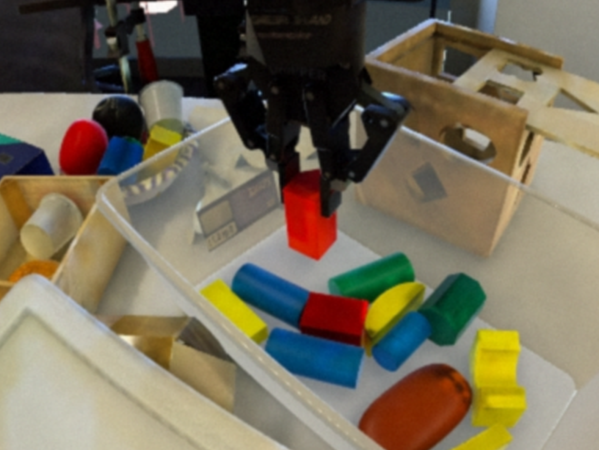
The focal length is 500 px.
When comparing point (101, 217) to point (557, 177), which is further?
point (557, 177)

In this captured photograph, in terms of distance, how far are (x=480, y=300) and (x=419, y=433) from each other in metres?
0.112

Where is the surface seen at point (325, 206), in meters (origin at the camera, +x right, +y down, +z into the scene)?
(0.018, -0.013, 0.352)

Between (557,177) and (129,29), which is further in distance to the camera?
(129,29)

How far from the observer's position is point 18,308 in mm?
291

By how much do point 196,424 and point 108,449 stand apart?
5.4 centimetres

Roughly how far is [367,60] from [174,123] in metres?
0.217

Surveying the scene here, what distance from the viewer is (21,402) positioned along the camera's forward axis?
0.257 meters

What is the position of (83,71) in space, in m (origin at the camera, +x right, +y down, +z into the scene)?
(-0.420, -0.295, 0.869)

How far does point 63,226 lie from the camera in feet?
1.353

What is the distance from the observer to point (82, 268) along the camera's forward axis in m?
0.362

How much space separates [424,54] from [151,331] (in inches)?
13.80

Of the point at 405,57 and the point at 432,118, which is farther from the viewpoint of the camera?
the point at 405,57

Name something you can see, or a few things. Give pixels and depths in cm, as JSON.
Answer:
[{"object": "yellow arch", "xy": [490, 386], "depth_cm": 28.3}, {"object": "red block", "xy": [306, 212], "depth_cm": 35.9}, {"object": "reddish-brown oval toy", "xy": [402, 416], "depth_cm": 28.2}, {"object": "blue cylinder", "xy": [315, 364], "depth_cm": 31.0}]

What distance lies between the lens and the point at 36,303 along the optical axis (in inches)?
11.54

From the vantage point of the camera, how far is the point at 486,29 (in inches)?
61.85

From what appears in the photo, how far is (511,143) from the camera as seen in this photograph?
32.8cm

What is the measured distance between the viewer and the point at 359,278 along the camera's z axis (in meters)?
0.356
